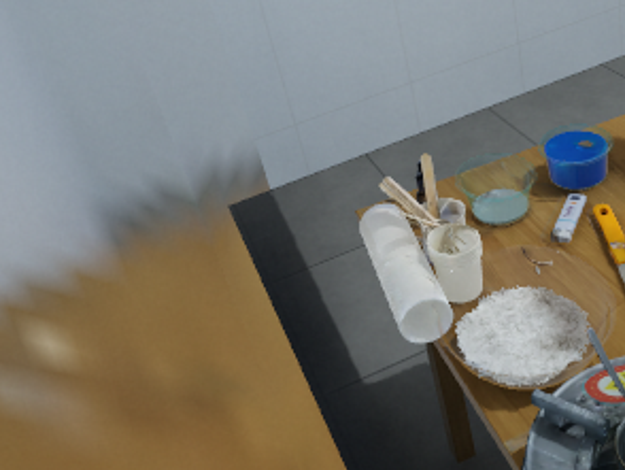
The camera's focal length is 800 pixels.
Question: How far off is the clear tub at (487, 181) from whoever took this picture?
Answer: 114.9 cm

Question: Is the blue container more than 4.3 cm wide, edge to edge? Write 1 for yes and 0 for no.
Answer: 1

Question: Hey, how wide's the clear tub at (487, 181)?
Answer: 9.9 cm

